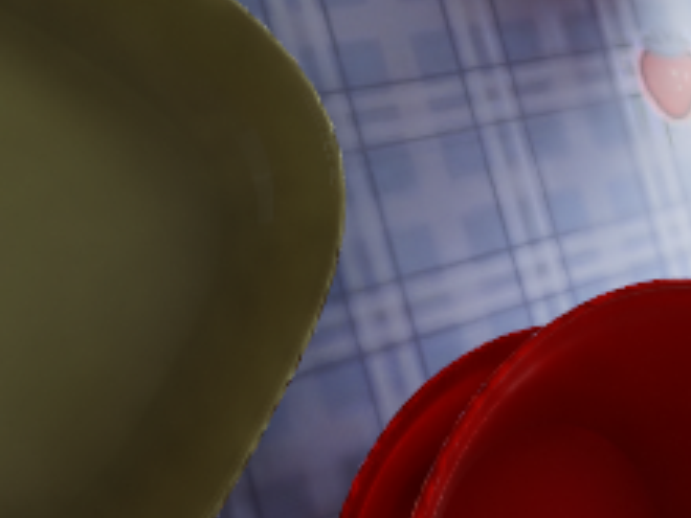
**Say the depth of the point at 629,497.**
16.1 cm

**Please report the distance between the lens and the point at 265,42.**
16.2 cm

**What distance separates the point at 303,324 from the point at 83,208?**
5.6 cm

